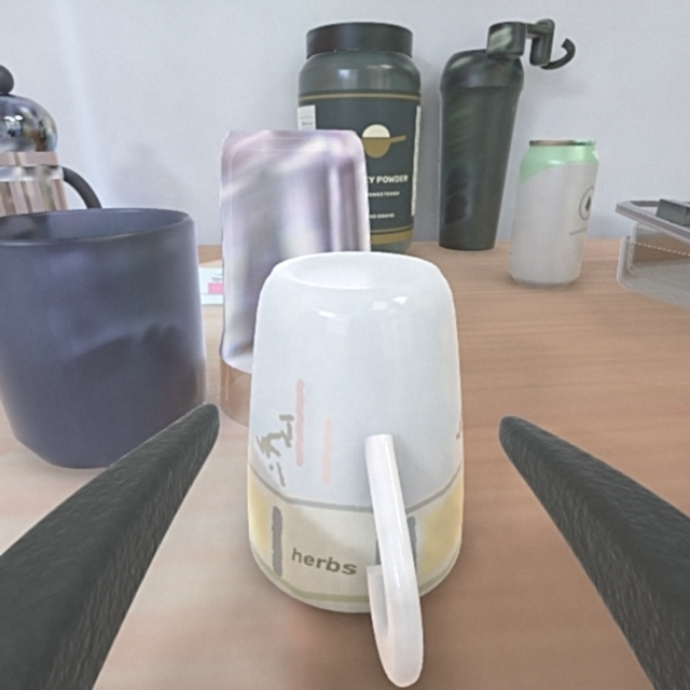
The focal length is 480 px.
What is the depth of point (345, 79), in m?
0.465
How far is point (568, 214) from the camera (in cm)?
40.2
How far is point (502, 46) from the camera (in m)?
0.476
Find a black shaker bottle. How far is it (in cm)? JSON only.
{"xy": [478, 126], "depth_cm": 52.3}
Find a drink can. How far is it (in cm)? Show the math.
Location: (550, 249)
Endpoints: (544, 286), (562, 140)
Size in pixels = √((562 - 544)² + (286 - 140)²) = 147 px
True size ≈ 12.0 cm
Distance = focal length × true size / size in pixels = 480 × 12.0 / 147 = 39.2 cm
